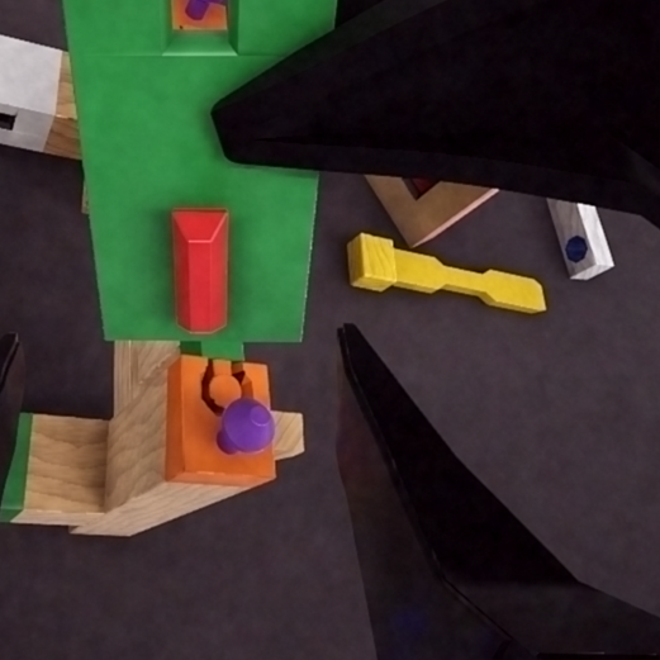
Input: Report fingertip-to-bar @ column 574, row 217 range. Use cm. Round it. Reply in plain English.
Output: It measures 37 centimeters.
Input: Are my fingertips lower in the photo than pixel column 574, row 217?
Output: Yes.
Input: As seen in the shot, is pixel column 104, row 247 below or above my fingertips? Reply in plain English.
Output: Pixel column 104, row 247 appears above the fingertips in the shot.
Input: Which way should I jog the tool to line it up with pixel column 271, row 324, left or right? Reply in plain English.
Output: That's right.
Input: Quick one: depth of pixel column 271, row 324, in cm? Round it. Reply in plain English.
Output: About 16 centimeters from the camera.
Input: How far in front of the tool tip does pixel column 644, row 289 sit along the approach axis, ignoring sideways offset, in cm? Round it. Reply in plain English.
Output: Pixel column 644, row 289: 25 centimeters.
